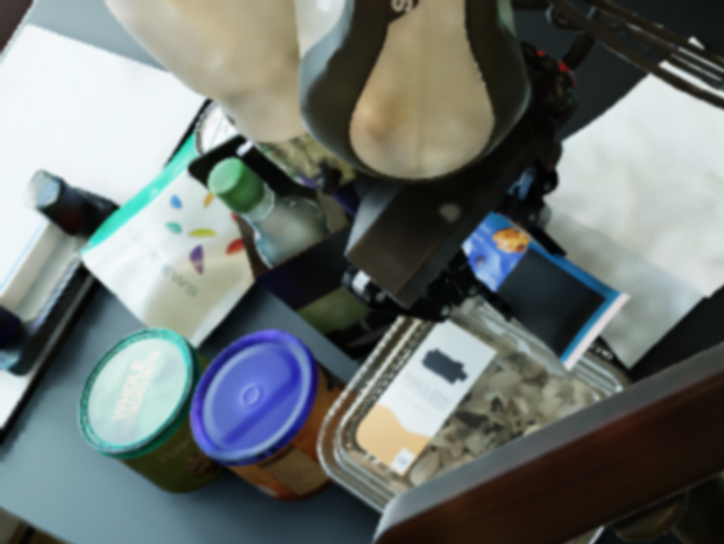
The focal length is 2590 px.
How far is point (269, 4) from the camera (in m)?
1.176
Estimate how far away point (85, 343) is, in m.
1.739
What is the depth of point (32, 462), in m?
1.712
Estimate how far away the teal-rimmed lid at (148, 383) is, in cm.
160.5
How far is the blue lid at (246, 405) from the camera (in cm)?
156.1
